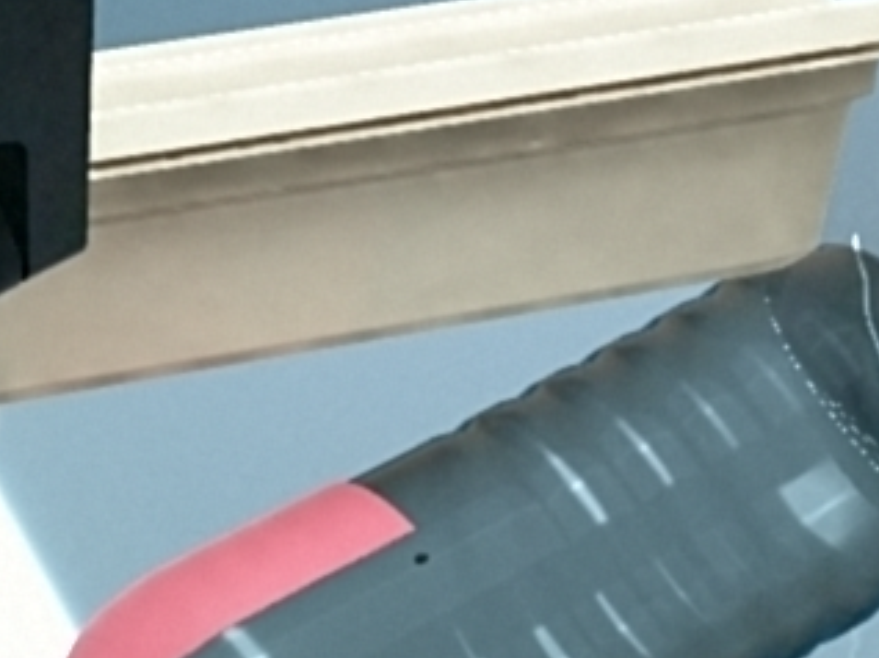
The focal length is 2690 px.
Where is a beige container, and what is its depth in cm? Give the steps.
Pixel: (440, 225)
Opposite edges: (429, 6), (483, 320)
Size in pixels = √((483 - 429)² + (320 - 6)²) = 319 px
Real size ≈ 4.7 cm
Distance = focal length · real size / size in pixels = 2690 · 4.7 / 319 = 39.6 cm
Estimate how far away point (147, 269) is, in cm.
37.0
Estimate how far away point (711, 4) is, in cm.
38.9
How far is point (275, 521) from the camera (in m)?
0.374
